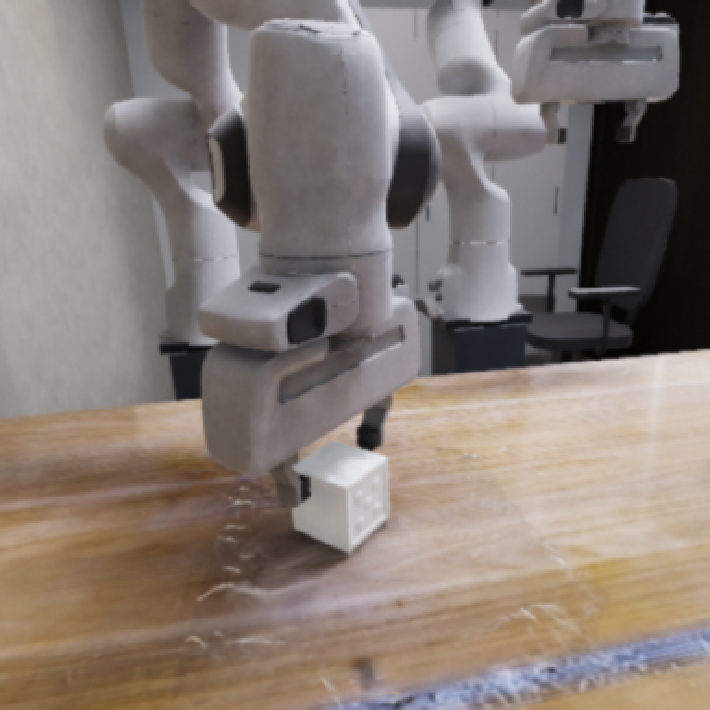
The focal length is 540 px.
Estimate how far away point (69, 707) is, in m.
0.279
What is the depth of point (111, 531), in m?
0.424
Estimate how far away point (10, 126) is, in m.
1.361
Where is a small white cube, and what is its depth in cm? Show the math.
Position in the image: (341, 470)
Opposite edges: (341, 442), (341, 549)
Size in the image = 549 - 442 = 107 px
True size ≈ 8.1 cm
Distance = focal length × true size / size in the image = 540 × 8.1 / 107 = 40.9 cm
